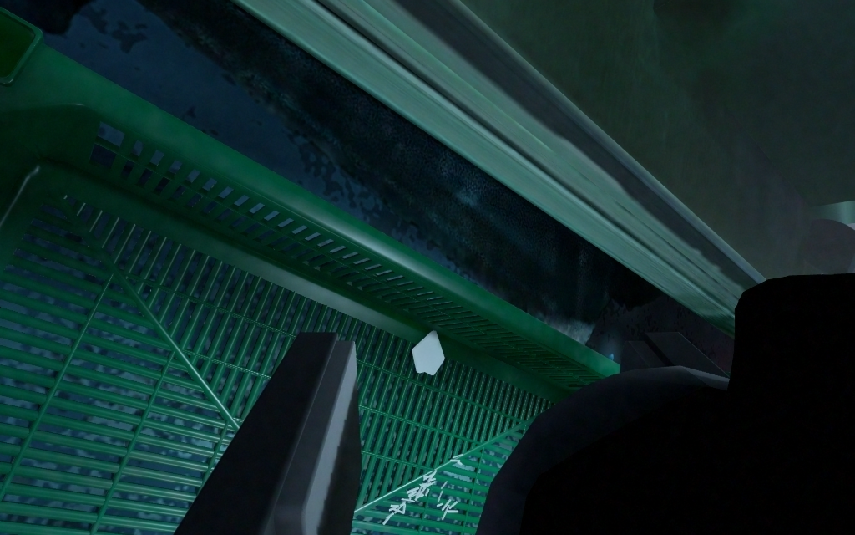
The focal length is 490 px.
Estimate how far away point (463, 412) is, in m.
0.325
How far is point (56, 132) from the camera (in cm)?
17.6
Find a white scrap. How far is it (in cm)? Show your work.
Pixel: (423, 361)
Edge pixels: (423, 339), (433, 375)
Size in the image = √((433 - 423)² + (375 - 339)²) = 37 px
Actual size ≈ 2.4 cm
Depth = focal length × actual size / size in the image = 490 × 2.4 / 37 = 31.8 cm
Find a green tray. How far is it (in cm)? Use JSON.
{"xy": [64, 122], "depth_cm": 16.9}
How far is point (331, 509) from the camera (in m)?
0.062
